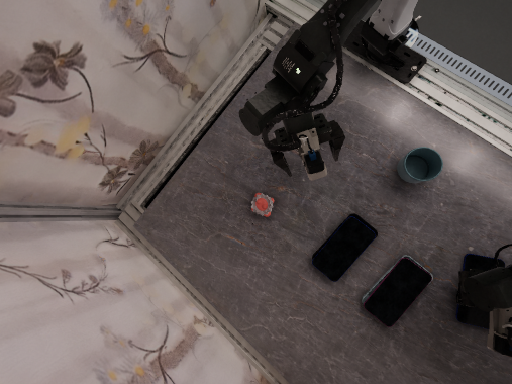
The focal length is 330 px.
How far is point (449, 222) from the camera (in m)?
0.734
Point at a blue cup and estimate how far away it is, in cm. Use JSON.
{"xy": [421, 163], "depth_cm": 75.8}
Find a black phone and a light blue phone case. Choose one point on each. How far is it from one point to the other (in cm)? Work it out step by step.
Black phone: at (339, 261), depth ≈ 76.9 cm
Light blue phone case: at (380, 280), depth ≈ 74.9 cm
Gap across the image ≈ 9.2 cm
Depth gap = 76.9 − 74.9 = 2.0 cm
Straight-line distance = √(gap across the image² + depth gap²) = √(9.2² + 2.0²) = 9.4 cm
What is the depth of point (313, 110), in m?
0.482
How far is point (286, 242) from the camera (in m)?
0.825
